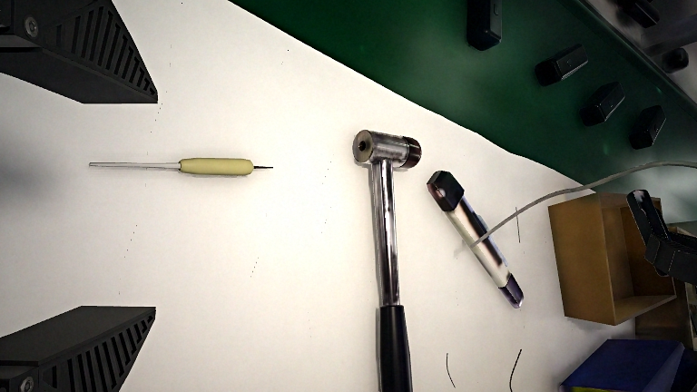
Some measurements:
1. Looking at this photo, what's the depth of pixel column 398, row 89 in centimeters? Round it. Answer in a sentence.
Pixel column 398, row 89 is at a depth of 52 centimetres.
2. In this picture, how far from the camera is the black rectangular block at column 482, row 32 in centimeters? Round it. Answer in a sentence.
From the lens, the black rectangular block at column 482, row 32 is about 59 centimetres away.
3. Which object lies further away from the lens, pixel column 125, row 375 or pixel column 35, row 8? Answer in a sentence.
Between pixel column 125, row 375 and pixel column 35, row 8, the one lying at greater depth is pixel column 125, row 375.
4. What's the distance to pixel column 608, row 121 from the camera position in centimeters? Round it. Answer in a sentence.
Pixel column 608, row 121 appears at a camera distance of 82 centimetres.
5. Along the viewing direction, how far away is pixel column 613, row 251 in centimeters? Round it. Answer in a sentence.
Pixel column 613, row 251 sits 72 centimetres from the camera.
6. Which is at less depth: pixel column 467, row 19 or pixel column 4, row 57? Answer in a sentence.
Looking at pixel column 467, row 19 and pixel column 4, row 57, what sits nearer the lens is pixel column 4, row 57.
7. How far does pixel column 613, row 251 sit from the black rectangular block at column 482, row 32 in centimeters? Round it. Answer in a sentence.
The Euclidean distance from the black rectangular block at column 482, row 32 to pixel column 613, row 251 measures 36 centimetres.
